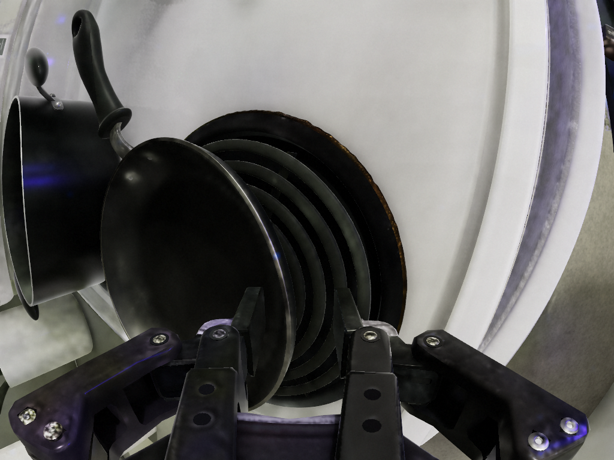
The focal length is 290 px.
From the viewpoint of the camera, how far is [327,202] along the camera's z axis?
15.8cm

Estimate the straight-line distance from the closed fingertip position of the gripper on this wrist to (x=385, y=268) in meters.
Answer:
0.057

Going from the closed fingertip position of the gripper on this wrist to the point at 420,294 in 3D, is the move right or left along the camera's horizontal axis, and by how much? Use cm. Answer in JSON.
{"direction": "right", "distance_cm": 6.9}

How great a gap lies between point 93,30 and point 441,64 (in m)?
0.263

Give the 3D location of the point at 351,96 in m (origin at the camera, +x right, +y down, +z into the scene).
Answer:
(0.025, -0.077, 0.155)

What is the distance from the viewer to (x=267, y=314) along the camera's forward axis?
0.183 metres

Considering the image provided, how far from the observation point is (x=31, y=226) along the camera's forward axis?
0.508ft

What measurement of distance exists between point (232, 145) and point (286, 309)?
110mm

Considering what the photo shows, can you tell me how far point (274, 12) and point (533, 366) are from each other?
137.7 cm

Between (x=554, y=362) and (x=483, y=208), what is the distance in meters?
1.283

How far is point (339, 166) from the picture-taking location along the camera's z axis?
0.161 m

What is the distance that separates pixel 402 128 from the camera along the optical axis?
146 mm

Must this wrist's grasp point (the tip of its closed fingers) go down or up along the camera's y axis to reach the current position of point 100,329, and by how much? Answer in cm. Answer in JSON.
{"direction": "down", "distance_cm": 11.9}

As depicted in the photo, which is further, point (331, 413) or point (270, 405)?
point (270, 405)

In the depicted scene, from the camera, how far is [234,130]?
18.9 centimetres

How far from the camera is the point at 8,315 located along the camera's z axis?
0.271 m

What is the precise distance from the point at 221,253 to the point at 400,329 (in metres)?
0.126

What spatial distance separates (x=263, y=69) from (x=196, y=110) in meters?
0.068

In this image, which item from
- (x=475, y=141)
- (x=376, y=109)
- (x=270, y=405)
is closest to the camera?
(x=475, y=141)

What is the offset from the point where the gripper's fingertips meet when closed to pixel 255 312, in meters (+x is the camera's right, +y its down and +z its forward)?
(-0.015, -0.004, -0.025)

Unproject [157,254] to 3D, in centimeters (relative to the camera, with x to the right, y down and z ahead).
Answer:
(-12.8, 2.1, 22.7)

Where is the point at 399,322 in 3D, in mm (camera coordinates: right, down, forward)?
(55, 55, 160)

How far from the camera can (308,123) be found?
167 millimetres

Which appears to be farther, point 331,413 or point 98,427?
point 331,413

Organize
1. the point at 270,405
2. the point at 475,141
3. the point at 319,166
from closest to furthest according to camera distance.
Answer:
1. the point at 475,141
2. the point at 319,166
3. the point at 270,405

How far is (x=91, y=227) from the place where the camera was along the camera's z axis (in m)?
0.210
